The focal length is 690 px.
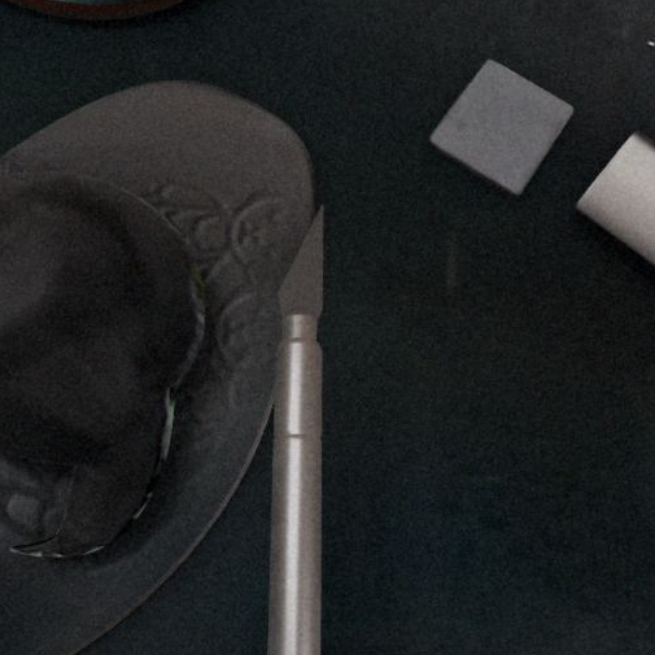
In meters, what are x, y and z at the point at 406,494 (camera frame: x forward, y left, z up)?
(0.165, -0.019, -0.041)

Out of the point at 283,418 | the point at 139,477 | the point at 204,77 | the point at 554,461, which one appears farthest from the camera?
the point at 204,77

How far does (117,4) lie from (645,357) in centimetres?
17.6

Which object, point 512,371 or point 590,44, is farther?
point 590,44

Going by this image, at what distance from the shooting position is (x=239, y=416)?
0.548 feet

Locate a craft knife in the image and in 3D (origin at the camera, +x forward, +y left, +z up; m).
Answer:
(298, 606), at (0.104, 0.004, -0.044)

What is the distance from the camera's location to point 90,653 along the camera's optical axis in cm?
14.7

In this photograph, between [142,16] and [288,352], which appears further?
[142,16]

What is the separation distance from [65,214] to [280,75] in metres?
0.09

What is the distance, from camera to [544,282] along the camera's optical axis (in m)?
0.19

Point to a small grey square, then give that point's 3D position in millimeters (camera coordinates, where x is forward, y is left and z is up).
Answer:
[519, 125], at (205, -56, 58)

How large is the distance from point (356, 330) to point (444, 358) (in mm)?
24

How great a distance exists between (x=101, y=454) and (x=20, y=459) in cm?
3.0

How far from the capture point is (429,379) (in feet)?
0.58

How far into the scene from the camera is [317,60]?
0.21 m

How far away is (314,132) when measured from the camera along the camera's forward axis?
0.20 metres

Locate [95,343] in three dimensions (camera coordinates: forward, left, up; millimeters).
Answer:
(138, 46, -3)

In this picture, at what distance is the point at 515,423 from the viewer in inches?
6.85

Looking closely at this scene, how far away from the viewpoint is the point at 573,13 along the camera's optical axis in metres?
0.23
